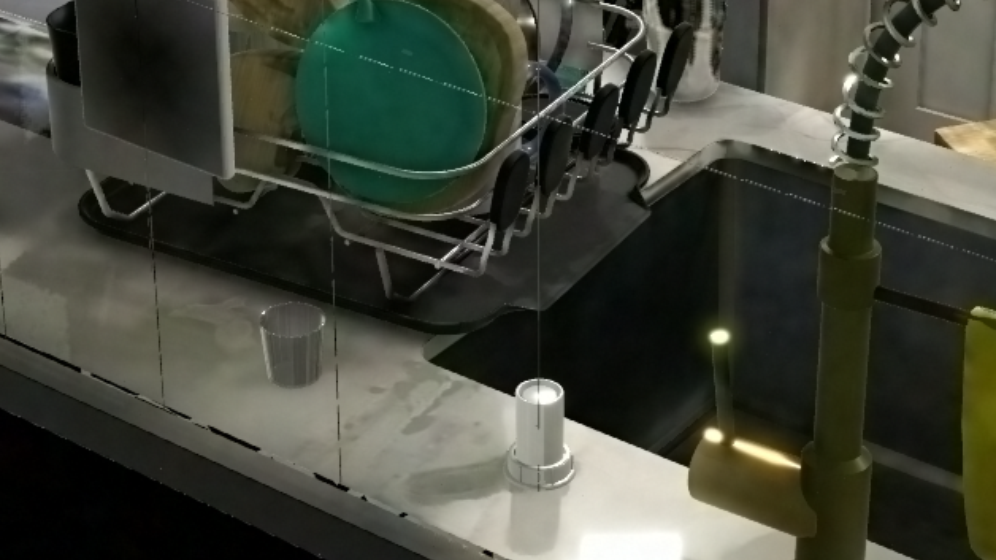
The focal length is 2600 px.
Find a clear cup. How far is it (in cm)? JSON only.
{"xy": [303, 324], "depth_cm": 173.5}
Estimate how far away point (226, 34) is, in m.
1.55
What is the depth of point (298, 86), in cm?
177.5
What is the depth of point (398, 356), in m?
1.75
